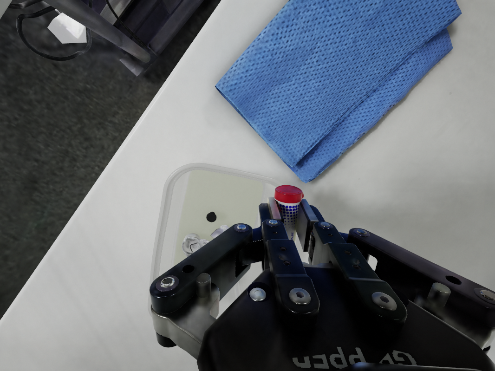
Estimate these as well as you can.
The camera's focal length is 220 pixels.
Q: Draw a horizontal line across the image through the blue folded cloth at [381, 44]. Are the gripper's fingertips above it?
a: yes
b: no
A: b: no
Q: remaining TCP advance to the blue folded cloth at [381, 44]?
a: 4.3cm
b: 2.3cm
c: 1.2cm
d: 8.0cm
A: d: 8.0cm
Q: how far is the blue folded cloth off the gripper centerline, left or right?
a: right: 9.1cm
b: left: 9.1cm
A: a: right: 9.1cm
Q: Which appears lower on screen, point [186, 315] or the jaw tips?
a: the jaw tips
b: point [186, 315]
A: b: point [186, 315]
